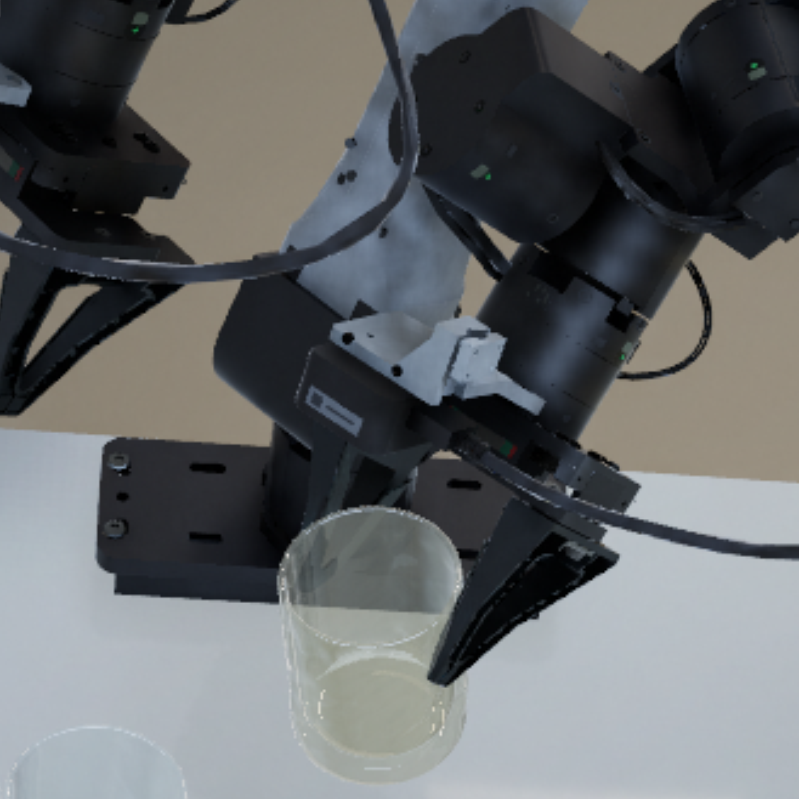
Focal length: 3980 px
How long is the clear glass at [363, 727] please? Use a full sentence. The estimated length of the clear glass at [363, 727] is 11 centimetres.
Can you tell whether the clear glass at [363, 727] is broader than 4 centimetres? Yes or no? yes
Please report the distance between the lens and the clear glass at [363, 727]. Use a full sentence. From the look of it, the clear glass at [363, 727] is 148 centimetres from the camera.
